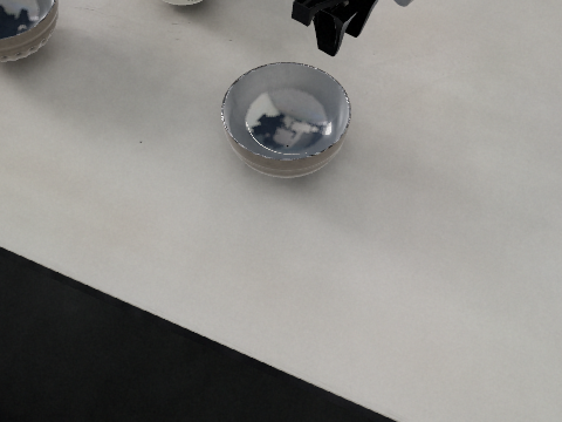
As for pixel (x=533, y=102) and pixel (x=182, y=368), the farther away is pixel (x=182, y=368).
The distance from the camera to pixel (x=102, y=386) exceeds that to pixel (x=507, y=87) by 58.2 cm.
The vector from pixel (x=132, y=88) to the steel bowl at (x=314, y=121) has a length of 23.0 cm.
Of pixel (x=402, y=394) and the steel bowl at (x=314, y=121), the more distant from the viewpoint is the steel bowl at (x=314, y=121).
